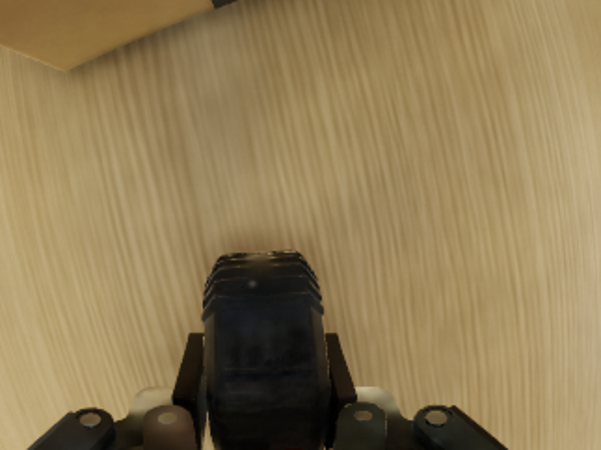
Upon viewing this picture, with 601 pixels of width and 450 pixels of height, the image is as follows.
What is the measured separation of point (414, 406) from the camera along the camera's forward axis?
214 millimetres

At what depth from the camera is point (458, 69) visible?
0.195 metres

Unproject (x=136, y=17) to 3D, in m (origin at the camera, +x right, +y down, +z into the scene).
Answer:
(-0.057, -0.072, 0.153)

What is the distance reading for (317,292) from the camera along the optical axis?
140 mm

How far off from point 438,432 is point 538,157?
0.470 feet

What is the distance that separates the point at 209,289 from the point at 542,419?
0.635ft

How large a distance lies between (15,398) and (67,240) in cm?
8.7

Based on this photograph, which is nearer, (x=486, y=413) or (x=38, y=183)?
(x=38, y=183)

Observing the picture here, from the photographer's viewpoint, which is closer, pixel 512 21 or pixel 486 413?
pixel 512 21

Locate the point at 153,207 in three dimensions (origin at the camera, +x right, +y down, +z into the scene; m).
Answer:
(-0.059, -0.007, 0.191)

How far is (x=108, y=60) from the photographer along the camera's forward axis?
0.181 meters

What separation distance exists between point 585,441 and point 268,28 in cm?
27.2

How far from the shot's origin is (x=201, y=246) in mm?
195

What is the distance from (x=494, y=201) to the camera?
204mm

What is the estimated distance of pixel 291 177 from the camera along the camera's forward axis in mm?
195

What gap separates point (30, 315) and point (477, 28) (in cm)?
23.5

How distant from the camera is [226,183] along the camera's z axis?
0.193m

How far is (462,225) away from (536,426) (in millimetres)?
121

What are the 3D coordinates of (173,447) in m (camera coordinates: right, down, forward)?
(-0.029, 0.053, 0.105)

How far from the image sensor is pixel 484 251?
0.207 m
